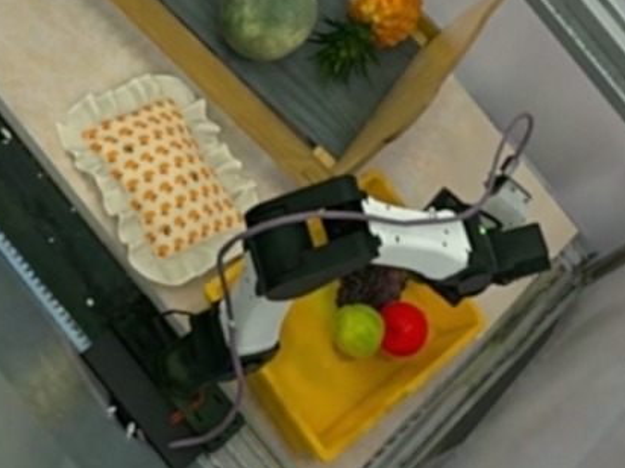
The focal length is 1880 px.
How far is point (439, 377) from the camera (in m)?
2.47
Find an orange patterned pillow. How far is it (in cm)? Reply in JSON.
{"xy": [147, 176], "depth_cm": 230.0}
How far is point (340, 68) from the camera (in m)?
2.50
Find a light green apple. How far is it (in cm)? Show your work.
Location: (349, 327)
Endpoints: (358, 304), (358, 357)
Span in pixels = 357 - 304 = 53 px
Real span ≈ 6.6 cm
Depth = focal length × real span / span in pixels = 1880 × 6.6 / 53 = 234.1 cm
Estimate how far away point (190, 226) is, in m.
2.30
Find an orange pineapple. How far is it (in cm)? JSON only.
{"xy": [390, 17], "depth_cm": 252.0}
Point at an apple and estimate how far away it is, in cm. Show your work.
Location: (411, 320)
Endpoints: (402, 301), (405, 357)
Span in pixels = √((405 - 402)² + (357 - 301)²) = 56 px
Real span ≈ 7.1 cm
Depth = focal length × real span / span in pixels = 1880 × 7.1 / 56 = 238.4 cm
